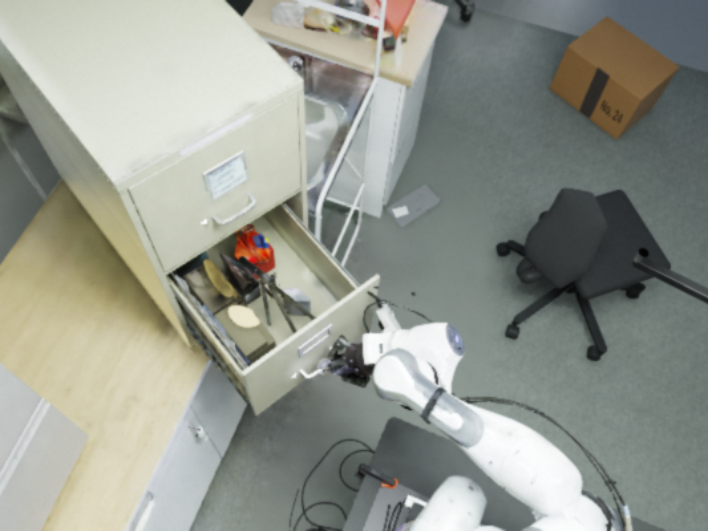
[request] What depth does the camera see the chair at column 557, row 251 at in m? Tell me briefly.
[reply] 2.36 meters from the camera.
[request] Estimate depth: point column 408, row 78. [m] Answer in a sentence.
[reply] The camera is 2.26 meters from point column 408, row 78.
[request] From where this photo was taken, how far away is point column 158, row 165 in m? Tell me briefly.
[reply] Maybe 1.12 meters.
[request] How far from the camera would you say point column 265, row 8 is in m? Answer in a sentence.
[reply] The camera is 2.38 meters from point column 265, row 8.
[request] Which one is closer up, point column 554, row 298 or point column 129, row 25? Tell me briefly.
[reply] Point column 129, row 25, I think.
